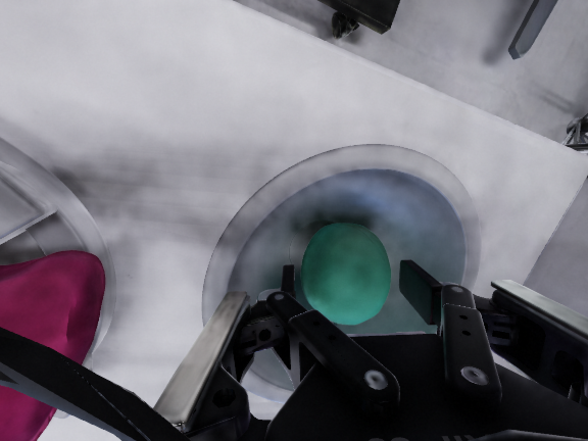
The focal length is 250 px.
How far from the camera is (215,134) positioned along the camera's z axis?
98 millimetres

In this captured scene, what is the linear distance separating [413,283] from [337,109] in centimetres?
10.3

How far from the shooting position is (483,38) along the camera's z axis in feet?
1.805

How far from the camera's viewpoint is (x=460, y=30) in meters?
0.534

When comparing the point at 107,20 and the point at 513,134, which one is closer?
the point at 107,20

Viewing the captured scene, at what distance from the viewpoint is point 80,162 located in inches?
3.57

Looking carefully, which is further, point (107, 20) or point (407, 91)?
point (407, 91)

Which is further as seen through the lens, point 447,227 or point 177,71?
point 447,227

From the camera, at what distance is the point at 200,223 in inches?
4.25

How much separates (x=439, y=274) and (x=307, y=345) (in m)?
0.129

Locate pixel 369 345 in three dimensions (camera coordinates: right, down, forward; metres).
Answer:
(0.026, 0.043, 0.086)

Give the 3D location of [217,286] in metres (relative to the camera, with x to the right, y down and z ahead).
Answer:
(-0.036, 0.031, 0.118)

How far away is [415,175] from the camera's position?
12.4cm

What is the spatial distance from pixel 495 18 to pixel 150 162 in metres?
0.779

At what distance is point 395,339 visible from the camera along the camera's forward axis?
88 mm

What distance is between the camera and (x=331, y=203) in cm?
18.0

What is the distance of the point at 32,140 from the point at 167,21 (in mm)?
61
